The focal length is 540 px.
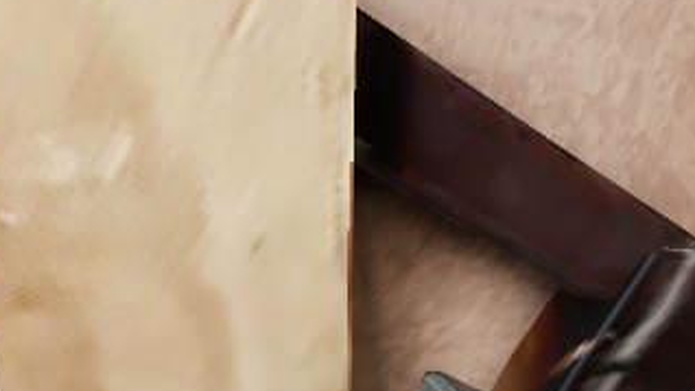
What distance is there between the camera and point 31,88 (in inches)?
2.50

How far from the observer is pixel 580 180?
131 millimetres

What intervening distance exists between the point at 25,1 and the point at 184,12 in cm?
2.0

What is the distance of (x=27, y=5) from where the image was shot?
62mm

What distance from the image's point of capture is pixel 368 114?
10.8cm

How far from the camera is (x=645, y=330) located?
142 mm

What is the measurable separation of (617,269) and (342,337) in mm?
75

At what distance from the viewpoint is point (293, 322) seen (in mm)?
85

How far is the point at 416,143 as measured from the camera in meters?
0.113

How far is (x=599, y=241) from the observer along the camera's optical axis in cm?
13.6

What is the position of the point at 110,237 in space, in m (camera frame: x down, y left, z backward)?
(0.006, 0.034, -0.071)

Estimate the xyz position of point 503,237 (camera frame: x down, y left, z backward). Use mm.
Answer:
(10, -28, -126)

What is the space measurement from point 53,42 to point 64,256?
0.029 m

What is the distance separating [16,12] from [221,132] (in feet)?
0.100

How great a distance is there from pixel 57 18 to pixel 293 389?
66 mm

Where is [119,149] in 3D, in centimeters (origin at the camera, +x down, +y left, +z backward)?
(-0.7, 3.2, -7.0)

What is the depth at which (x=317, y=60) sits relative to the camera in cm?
7.9
